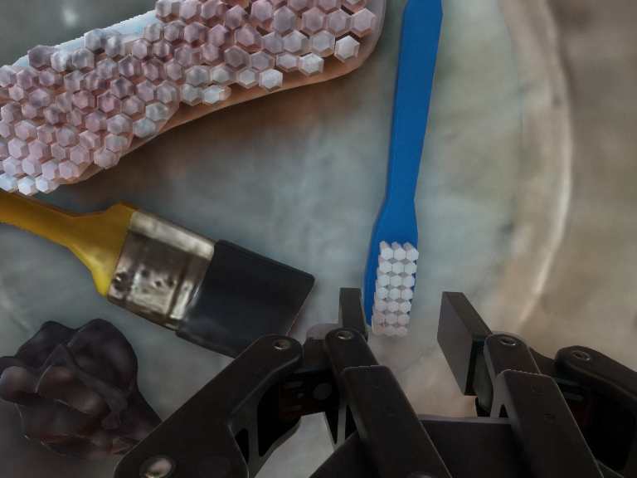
the yellow paintbrush near (133, 257) compared to the spot at (478, 353), nearer: spot at (478, 353)
camera-to-dark lumpy chunk near (52, 385) distance (millimeters): 189
real distance the yellow paintbrush near (133, 257) to the spot at (372, 182) (millimeters): 117
depth at the blue brush near (408, 132) (millimeters): 180
